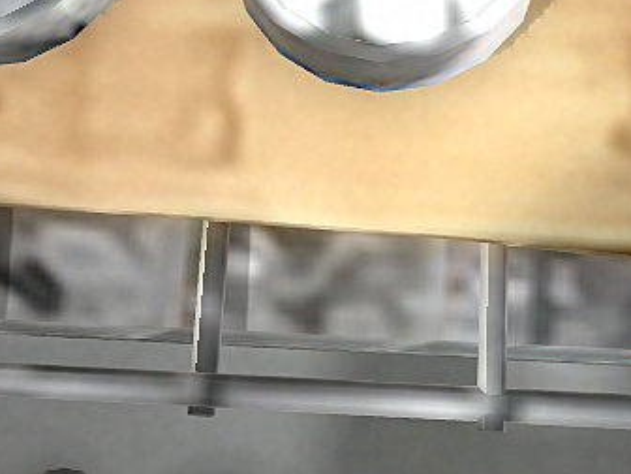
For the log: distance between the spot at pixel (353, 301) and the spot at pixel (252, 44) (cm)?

about 5.1 cm

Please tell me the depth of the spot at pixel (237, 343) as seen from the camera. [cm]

about 24.3 cm

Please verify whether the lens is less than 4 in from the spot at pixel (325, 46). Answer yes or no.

no

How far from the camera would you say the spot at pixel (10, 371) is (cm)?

about 20.8 cm

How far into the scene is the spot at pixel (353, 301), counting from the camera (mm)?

about 223 mm

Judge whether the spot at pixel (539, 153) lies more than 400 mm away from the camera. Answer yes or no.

no

